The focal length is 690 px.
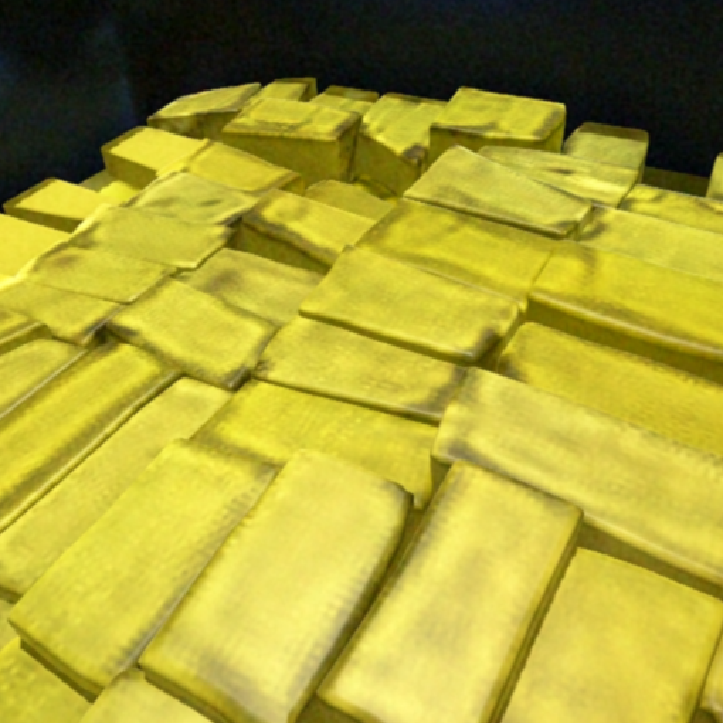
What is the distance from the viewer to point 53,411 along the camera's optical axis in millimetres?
141

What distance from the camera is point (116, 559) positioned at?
10.9cm

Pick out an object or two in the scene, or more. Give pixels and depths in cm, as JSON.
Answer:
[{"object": "yellow rectangular block", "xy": [319, 366], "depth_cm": 14.0}]

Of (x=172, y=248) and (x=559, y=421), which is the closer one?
(x=559, y=421)

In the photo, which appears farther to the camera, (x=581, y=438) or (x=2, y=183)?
(x=2, y=183)

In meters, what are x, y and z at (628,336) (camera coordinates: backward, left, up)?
(-0.136, -0.052, 0.005)

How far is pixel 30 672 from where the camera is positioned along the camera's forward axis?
0.103 m

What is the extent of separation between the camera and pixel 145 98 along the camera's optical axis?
25.9 centimetres

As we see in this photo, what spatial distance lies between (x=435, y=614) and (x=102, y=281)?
123 millimetres

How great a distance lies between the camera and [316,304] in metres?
0.151

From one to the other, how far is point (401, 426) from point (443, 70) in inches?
6.25

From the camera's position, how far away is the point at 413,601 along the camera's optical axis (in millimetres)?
96

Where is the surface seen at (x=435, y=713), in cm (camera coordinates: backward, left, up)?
(-8.5, -0.9, -4.3)

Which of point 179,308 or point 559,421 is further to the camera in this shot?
point 179,308

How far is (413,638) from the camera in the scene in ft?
0.301

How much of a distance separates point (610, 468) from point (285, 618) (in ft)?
0.184

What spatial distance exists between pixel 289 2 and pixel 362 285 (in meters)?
0.153

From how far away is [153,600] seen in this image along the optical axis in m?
0.103
